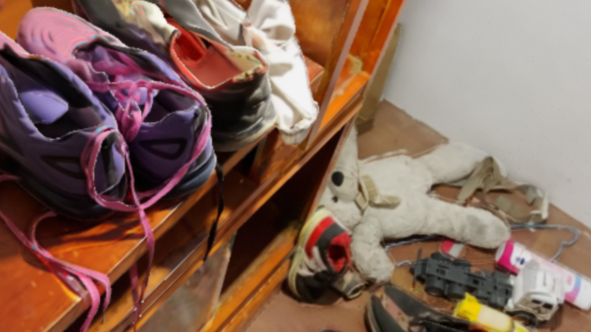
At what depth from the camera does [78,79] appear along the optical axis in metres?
0.878

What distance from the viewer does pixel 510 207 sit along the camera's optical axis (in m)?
1.952

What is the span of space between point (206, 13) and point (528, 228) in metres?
1.109

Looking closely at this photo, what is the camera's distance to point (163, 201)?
93.2cm

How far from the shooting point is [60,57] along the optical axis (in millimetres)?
921

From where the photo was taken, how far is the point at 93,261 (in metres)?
0.862

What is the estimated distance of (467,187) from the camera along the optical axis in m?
1.947

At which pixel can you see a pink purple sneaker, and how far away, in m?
[66,177], 0.852 m

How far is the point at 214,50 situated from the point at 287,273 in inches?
26.73

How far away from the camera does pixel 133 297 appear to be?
101.2 cm

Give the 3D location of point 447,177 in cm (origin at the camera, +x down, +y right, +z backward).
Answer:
(2.6, 31.6, -191.7)

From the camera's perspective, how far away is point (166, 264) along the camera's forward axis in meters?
1.053

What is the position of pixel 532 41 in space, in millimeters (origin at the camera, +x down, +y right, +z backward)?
(-238, 456, -1818)

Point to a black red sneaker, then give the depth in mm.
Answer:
(393, 318), 1662 mm
